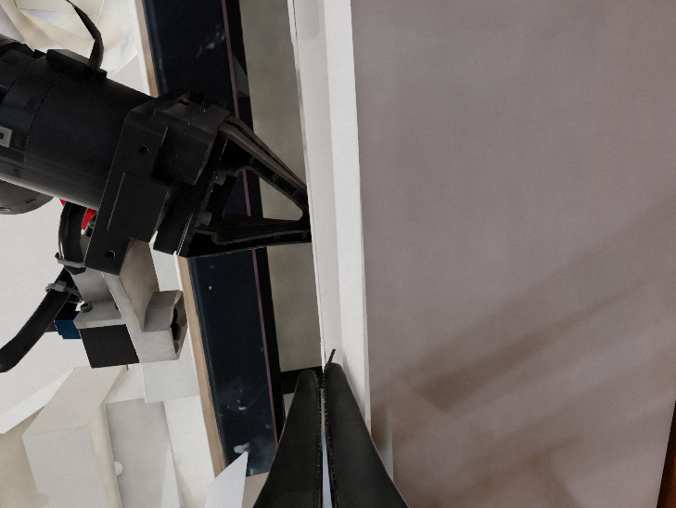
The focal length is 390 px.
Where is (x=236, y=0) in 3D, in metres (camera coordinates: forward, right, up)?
(0.707, -0.196, 0.490)

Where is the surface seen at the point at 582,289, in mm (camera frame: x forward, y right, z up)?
(83, 50, -7)

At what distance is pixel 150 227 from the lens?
142mm

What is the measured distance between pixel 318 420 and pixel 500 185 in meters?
0.057

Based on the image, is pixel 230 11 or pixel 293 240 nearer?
pixel 293 240

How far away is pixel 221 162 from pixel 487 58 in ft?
0.437

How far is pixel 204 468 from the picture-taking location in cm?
50.1

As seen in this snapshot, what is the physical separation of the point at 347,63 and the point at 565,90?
0.127 feet

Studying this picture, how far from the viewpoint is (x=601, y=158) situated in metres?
0.074

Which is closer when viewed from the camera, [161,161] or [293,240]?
[161,161]

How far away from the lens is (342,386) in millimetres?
88

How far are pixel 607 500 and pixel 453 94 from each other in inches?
4.42

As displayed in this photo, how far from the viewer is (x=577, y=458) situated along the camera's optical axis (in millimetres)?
100

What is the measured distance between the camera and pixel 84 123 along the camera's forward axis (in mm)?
144

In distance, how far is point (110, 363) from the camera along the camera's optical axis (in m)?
0.211

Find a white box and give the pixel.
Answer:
(140,477)

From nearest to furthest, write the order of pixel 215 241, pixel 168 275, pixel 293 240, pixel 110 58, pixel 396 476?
pixel 396 476 < pixel 215 241 < pixel 293 240 < pixel 168 275 < pixel 110 58

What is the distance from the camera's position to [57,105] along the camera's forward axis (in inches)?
5.55
